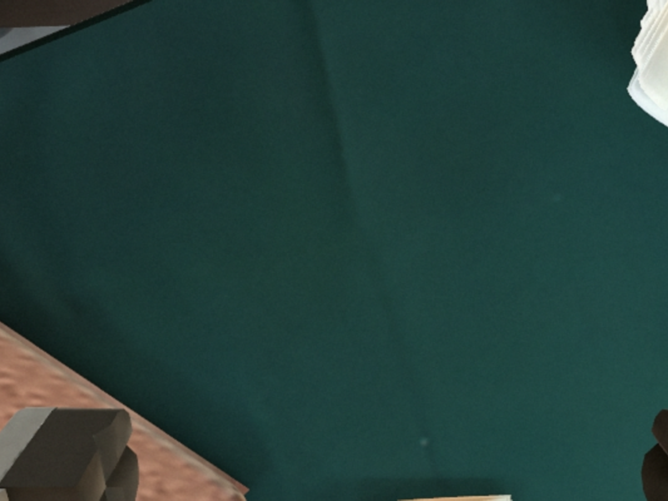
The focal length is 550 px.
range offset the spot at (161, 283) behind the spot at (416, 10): 5.3 cm
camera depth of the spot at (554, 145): 28.0 cm
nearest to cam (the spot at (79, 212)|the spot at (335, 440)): the spot at (79, 212)
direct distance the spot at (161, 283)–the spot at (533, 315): 21.3 cm
